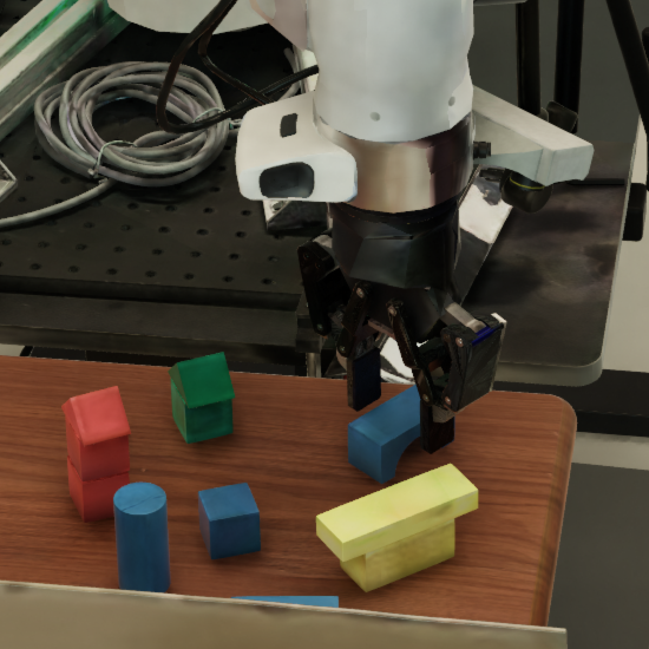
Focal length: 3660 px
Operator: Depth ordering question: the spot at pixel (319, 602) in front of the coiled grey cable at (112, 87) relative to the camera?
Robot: Yes.
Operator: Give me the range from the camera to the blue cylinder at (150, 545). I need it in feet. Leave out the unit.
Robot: 6.7
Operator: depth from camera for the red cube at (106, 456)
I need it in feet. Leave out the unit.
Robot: 6.9
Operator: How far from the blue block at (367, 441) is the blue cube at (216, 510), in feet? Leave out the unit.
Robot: 0.4
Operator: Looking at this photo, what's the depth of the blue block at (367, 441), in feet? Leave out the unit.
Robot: 7.0
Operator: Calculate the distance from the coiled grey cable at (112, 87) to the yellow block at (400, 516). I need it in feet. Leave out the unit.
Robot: 1.9
